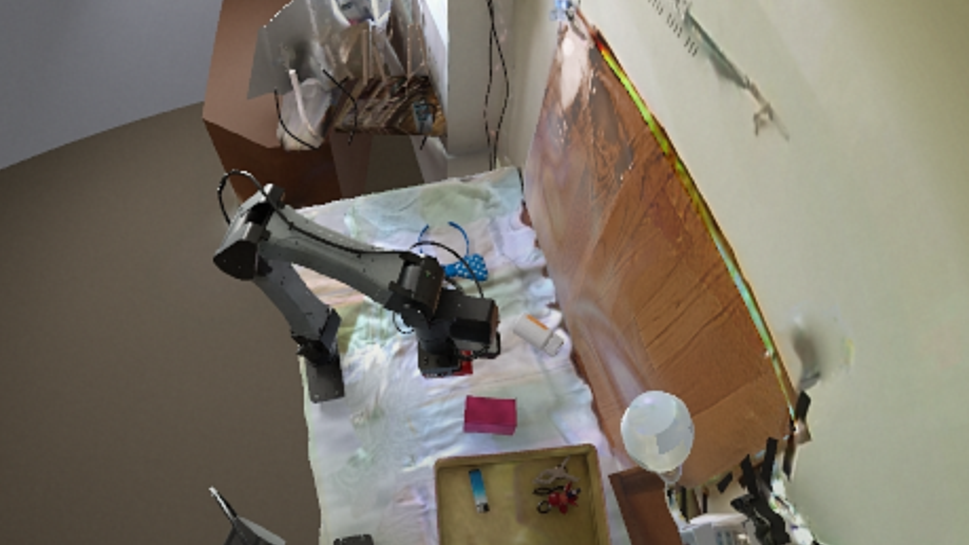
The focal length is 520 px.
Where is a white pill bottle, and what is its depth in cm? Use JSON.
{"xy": [535, 330], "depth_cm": 100.4}
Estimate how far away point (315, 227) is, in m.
0.647
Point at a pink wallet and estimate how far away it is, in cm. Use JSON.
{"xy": [495, 421], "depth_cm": 91.5}
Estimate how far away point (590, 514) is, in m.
0.867
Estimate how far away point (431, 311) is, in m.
0.671
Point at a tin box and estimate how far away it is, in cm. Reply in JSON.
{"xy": [514, 474], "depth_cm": 90.9}
